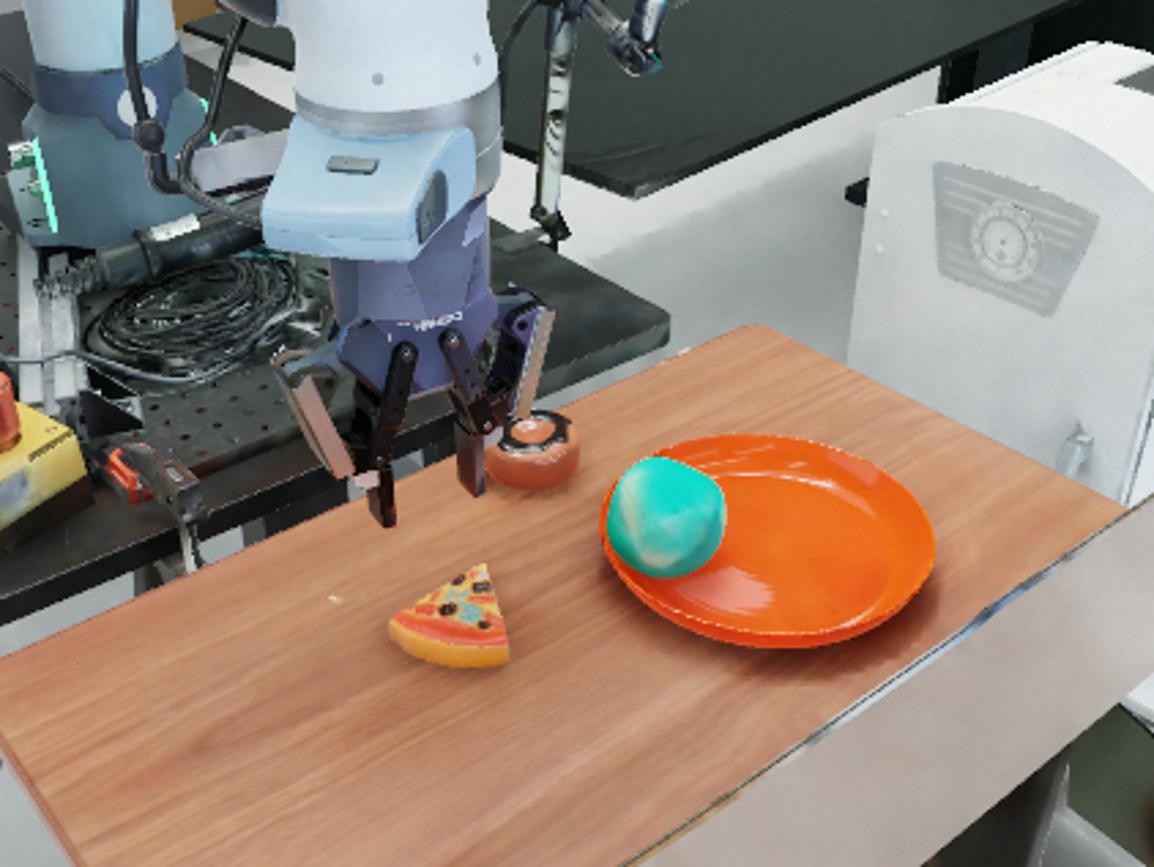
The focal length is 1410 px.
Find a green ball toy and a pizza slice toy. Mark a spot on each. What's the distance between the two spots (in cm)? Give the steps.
Green ball toy: pixel (679, 499), depth ≈ 74.9 cm
Pizza slice toy: pixel (468, 614), depth ≈ 74.1 cm
Offset across the image ≈ 12.7 cm
Depth offset = 74.9 − 74.1 = 0.8 cm
Straight-line distance = √(offset across the image² + depth offset²) = √(12.7² + 0.8²) = 12.7 cm
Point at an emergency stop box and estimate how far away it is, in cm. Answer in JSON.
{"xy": [23, 455], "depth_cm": 89.7}
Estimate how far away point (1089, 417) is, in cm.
102.9
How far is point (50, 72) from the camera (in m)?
1.068
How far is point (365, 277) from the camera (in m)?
0.619
